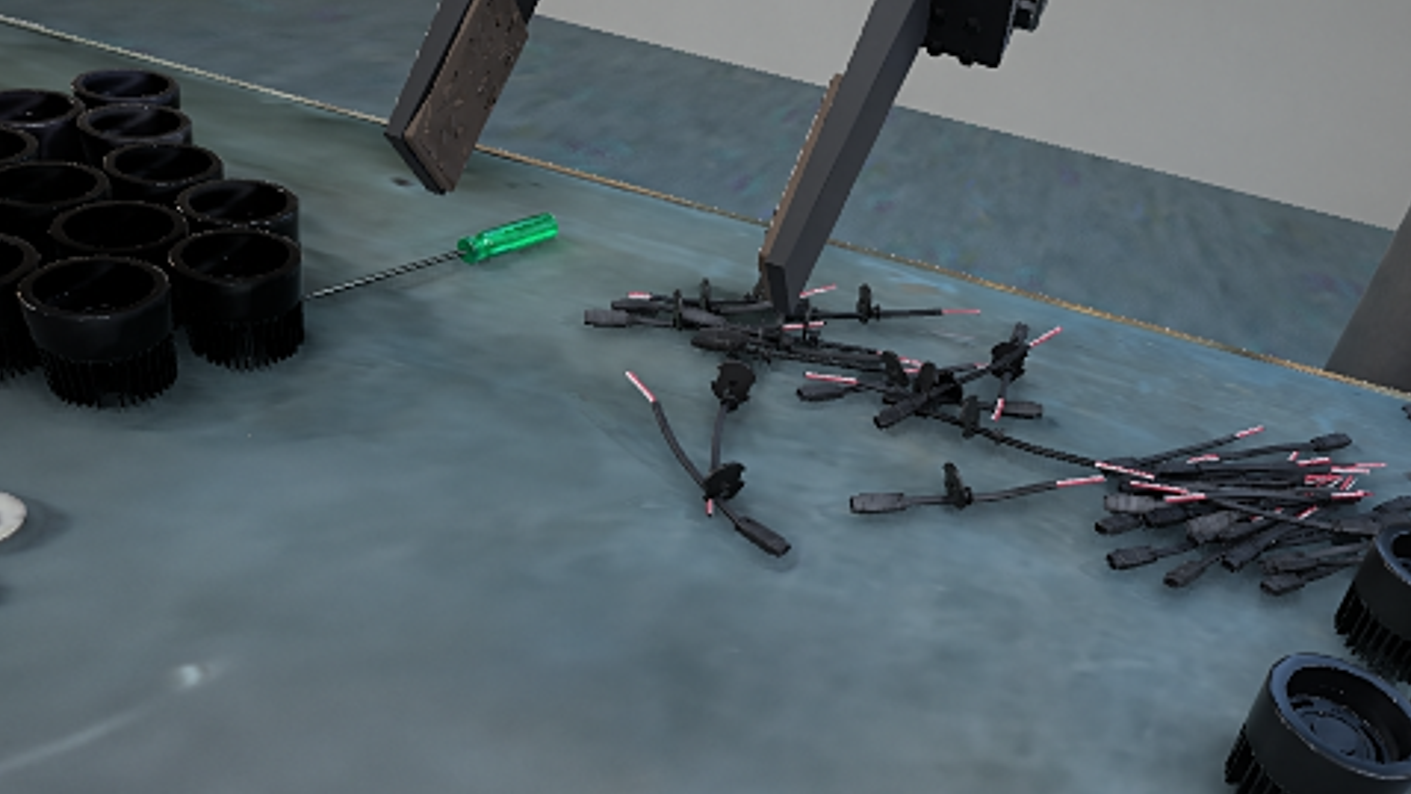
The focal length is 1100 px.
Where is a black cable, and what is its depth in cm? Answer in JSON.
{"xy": [954, 500], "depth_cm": 55.2}
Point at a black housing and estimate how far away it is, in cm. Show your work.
Pixel: (95, 305)
Edge pixels: (88, 257), (108, 392)
Span in pixels = √((108 − 88)² + (392 − 257)²) = 136 px
Actual span ≈ 6.4 cm
Depth = focal length × actual span / span in pixels = 1100 × 6.4 / 136 = 51.8 cm
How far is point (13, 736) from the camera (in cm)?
36.5
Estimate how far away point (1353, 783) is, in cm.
38.4
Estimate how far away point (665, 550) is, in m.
0.492
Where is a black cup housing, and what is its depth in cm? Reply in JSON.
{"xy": [1315, 742], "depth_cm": 38.9}
